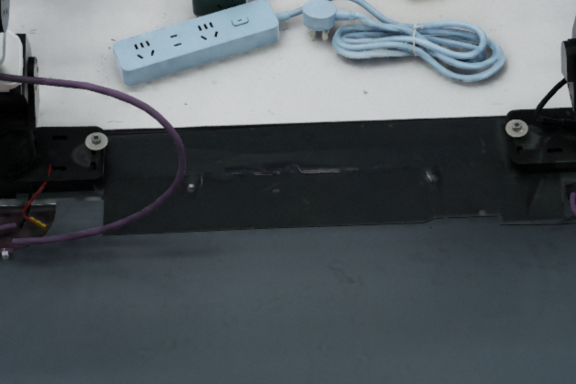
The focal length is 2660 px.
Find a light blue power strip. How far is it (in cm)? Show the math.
Location: (133, 56)
Opposite edges: (116, 65), (288, 14)
Apparent size = sqrt((288 - 116)^2 + (65 - 14)^2) = 179 px
Real size: about 19.3 cm
Depth = focal length * real size / apparent size = 2660 * 19.3 / 179 = 286.8 cm
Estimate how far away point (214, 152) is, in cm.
271.6
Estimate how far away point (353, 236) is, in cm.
264.5
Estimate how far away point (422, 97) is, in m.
2.766
